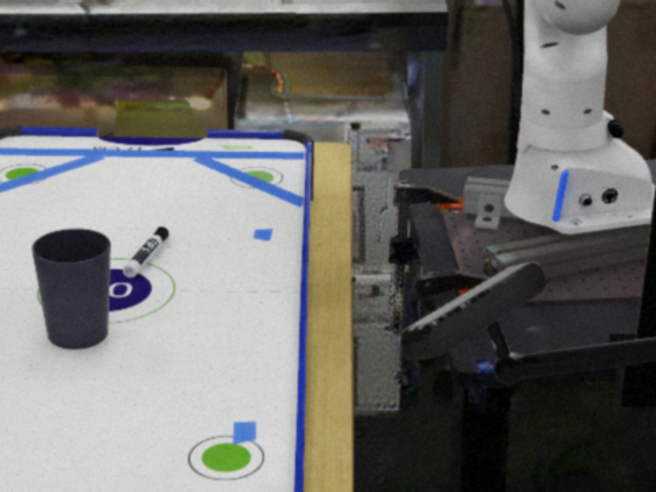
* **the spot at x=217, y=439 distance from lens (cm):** 146
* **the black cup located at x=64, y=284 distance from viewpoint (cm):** 157
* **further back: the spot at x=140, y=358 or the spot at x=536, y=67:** spot at x=536, y=67
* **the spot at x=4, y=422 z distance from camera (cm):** 148
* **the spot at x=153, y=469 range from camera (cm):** 141
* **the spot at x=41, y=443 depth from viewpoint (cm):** 145
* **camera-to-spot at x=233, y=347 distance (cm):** 163
